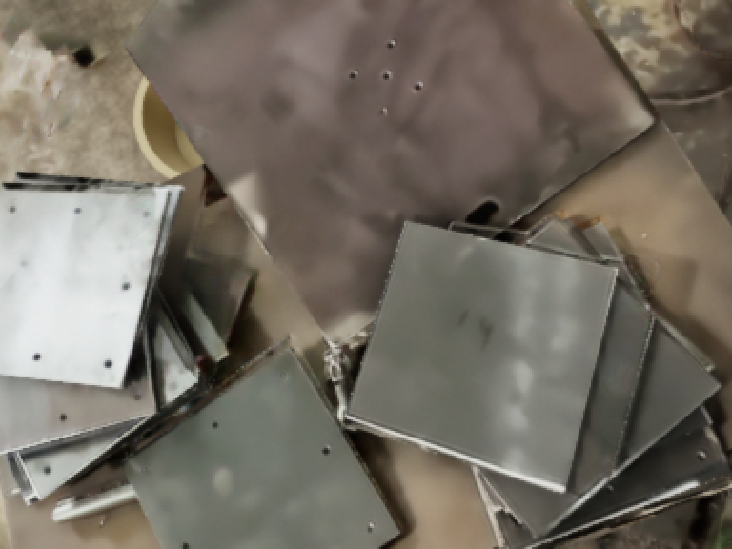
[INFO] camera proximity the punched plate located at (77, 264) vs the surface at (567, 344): surface at (567, 344)
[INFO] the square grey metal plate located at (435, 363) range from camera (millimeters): 370
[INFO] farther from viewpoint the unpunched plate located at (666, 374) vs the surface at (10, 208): surface at (10, 208)
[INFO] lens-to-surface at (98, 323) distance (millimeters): 405
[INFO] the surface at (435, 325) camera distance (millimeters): 376
